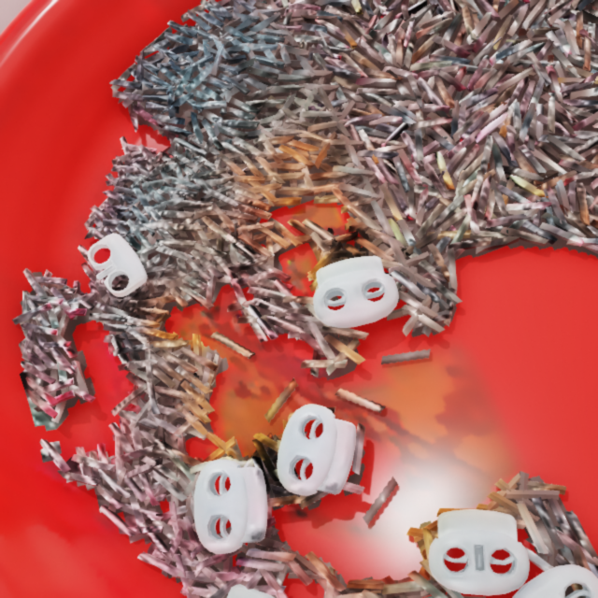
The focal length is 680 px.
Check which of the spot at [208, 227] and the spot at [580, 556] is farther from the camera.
The spot at [208, 227].
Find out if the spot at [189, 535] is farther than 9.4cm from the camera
Yes.
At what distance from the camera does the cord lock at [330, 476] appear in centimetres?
Roughly 16.4cm.
